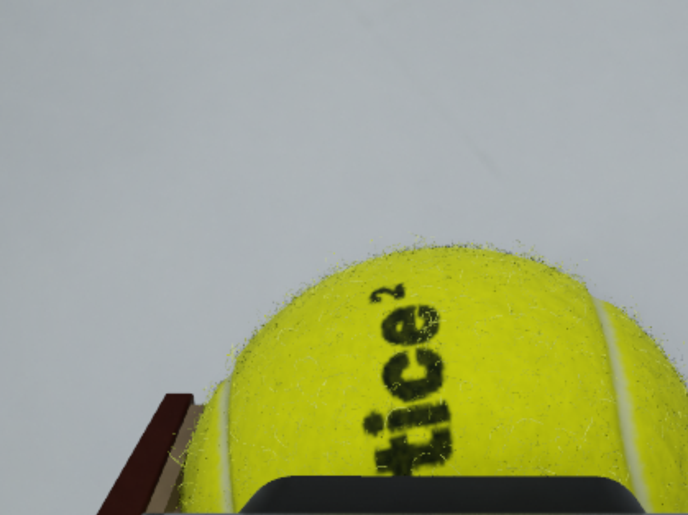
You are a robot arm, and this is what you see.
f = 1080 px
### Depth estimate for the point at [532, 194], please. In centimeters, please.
27 cm

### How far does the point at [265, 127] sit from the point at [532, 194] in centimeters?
8 cm

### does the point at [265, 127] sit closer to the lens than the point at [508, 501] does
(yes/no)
no

